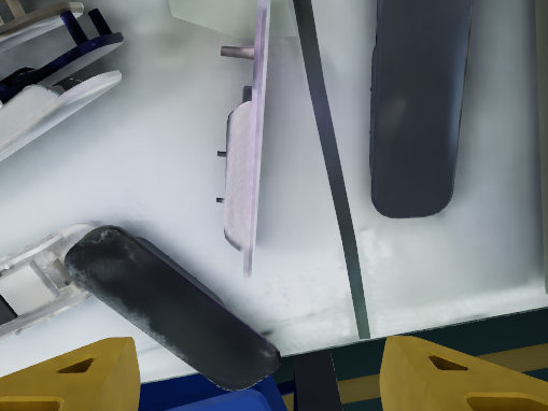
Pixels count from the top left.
How far back from the lens is the white casing located at (1, 124)?
Answer: Maybe 143 millimeters.
If I drew a straight line from the white casing located at (1, 124) to the pink casing located at (241, 235), how long would it be?
Answer: 86 millimeters
Give me the depth of the pink casing located at (241, 235).
Answer: Estimated at 161 millimeters.
How far into the scene is point (468, 328), counting from the camera?
Answer: Roughly 1192 millimeters.
